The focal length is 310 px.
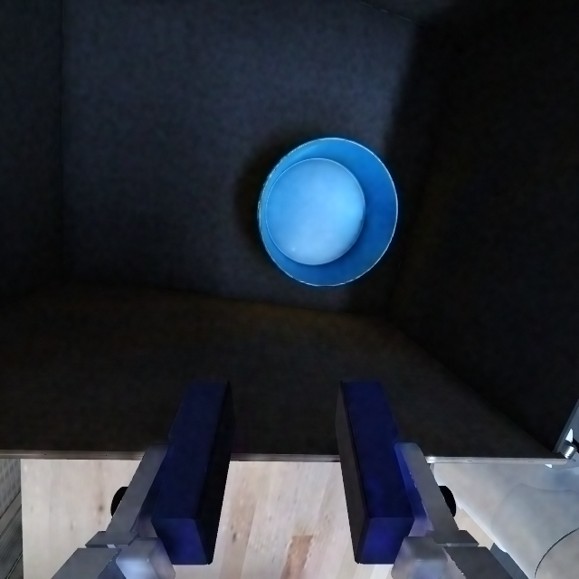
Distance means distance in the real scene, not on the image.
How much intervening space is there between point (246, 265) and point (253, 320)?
65 millimetres

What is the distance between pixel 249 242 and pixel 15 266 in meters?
0.17

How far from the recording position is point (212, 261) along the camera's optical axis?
0.969ft

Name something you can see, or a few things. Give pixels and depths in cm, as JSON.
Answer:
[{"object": "blue bowl", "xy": [335, 182], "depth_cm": 28.2}]

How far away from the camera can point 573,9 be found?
18.8 cm

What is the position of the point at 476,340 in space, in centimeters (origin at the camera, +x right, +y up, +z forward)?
(13.6, -3.7, 22.4)

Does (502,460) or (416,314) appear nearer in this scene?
(502,460)

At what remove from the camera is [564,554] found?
311 mm

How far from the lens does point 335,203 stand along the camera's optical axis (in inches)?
11.32

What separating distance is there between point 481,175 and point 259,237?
0.19 metres

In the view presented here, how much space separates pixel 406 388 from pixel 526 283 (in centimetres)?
10.0

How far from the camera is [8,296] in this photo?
0.21 m

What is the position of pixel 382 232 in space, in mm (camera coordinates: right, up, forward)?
(82, 50, 272)

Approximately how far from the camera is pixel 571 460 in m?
0.41

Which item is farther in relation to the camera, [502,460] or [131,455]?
[502,460]

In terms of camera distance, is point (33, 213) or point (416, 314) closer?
point (33, 213)

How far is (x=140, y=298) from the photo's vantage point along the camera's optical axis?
26.3 cm

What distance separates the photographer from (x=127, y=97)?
24.7cm
